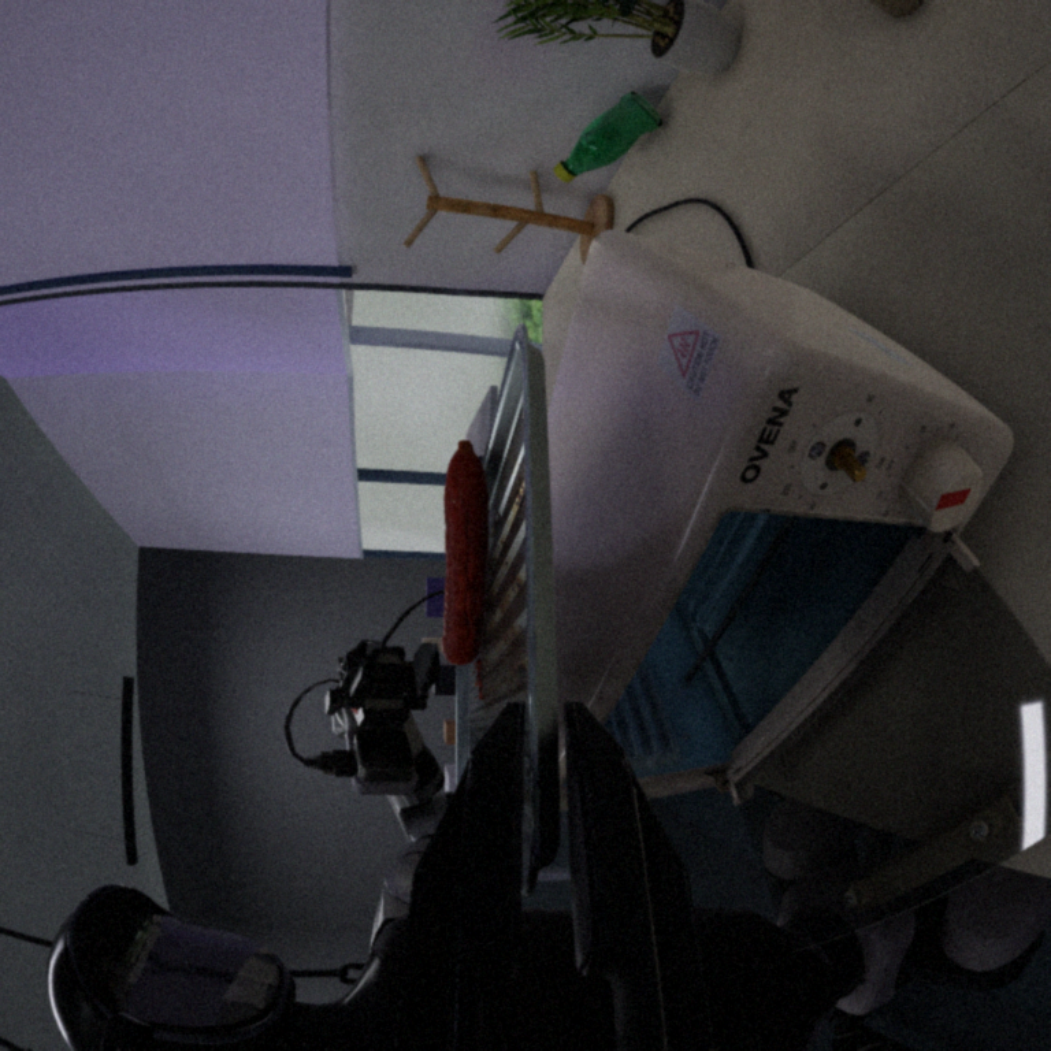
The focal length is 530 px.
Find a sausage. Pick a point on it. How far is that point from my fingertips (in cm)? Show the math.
Where the fingertips would meet: pixel (544, 707), depth: about 10.6 cm
Sausage: pixel (460, 649), depth: about 21.5 cm
Forward = object depth - fingertip depth = 21.5 - 10.6 = 10.9 cm
Right of the fingertips: about -3.1 cm
Down from the fingertips: about 1.3 cm
Straight-line distance = sqrt(forward^2 + right^2 + down^2) = sqrt(10.9^2 + (-3.1)^2 + 1.3^2) = 11.4 cm
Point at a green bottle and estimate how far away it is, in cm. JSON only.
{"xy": [613, 136], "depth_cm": 51.8}
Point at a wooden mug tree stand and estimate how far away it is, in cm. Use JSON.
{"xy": [597, 223], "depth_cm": 70.6}
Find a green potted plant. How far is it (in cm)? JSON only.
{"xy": [704, 49], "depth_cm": 34.7}
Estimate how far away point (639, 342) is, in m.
0.20
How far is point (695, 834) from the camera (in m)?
1.63
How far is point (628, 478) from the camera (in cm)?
20.6
